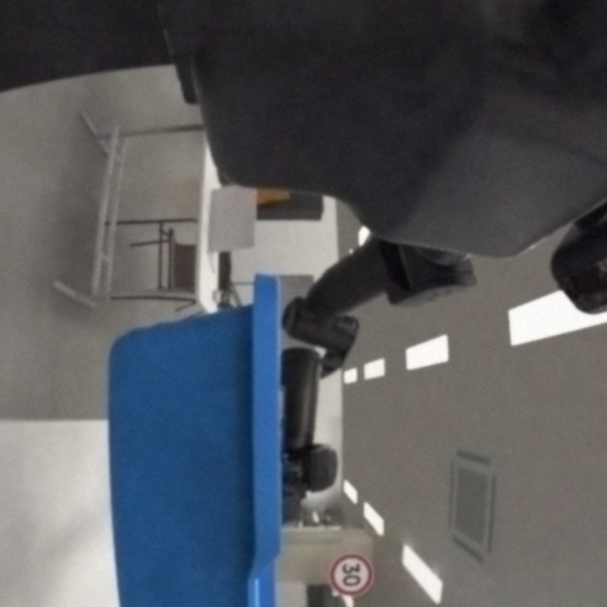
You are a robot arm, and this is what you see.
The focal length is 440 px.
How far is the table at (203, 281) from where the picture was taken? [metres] It's 1.912 m away.
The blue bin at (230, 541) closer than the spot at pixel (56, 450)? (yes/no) Yes
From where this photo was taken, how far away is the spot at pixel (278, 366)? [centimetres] 16.1 cm from the camera.
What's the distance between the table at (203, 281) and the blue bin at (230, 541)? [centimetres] Around 181.5 cm.
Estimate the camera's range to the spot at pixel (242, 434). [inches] The depth is 6.5 in.
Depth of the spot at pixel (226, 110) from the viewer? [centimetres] The camera is 26.5 cm from the spot at pixel (226, 110).
